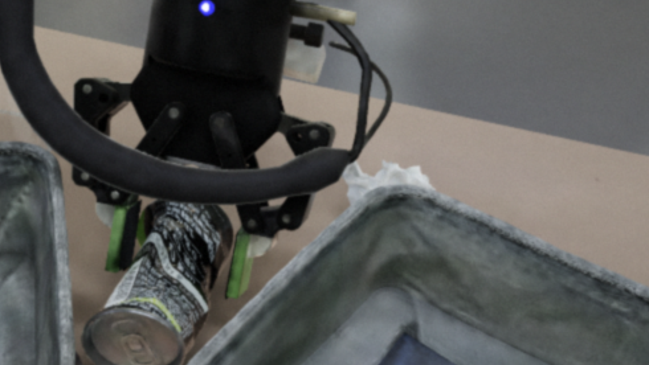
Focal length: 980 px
[request] Estimate the real-world distance between pixel (240, 348) and the crushed black can at (175, 298).
[reply] Approx. 70 millimetres
[request] How far is pixel (85, 152) away from pixel (313, 156)?
[reply] Approx. 113 millimetres
[request] Work out how far pixel (73, 134) is from the camera's viewpoint.
[reply] Approx. 478 millimetres
[request] Tell me how far into the scene the crushed black can at (175, 298) sits, measured from the camera.
[reply] Approx. 502 millimetres
[request] Guess how far pixel (412, 266) is from the lens.
[reply] Approx. 549 millimetres
[request] From the camera, how far is pixel (648, 327)?
[reply] Approx. 487 millimetres
[request] Estimate the distance between the camera and pixel (85, 152).
[reply] Approx. 478 millimetres
